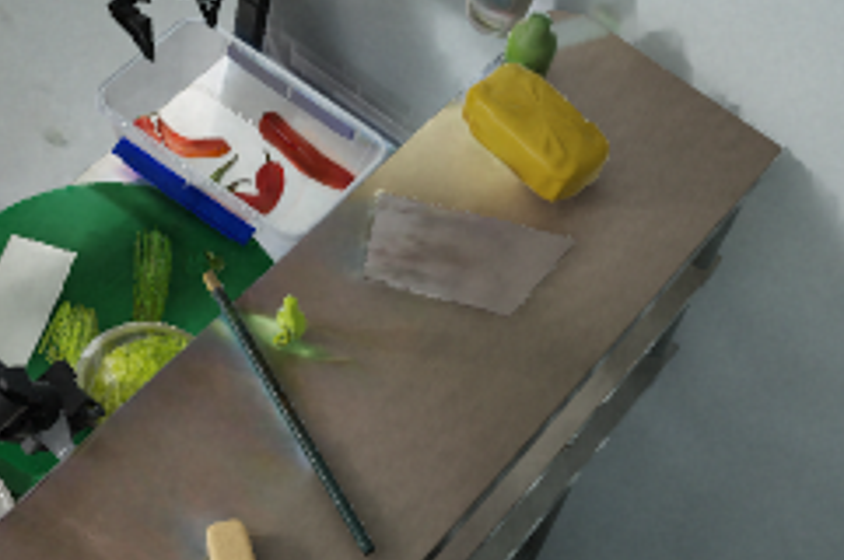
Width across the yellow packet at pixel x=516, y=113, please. 0.10 metres
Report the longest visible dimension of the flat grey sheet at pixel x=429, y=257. 0.20 metres
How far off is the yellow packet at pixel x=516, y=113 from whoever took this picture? 2.08 metres
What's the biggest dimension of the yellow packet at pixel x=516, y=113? 0.17 metres
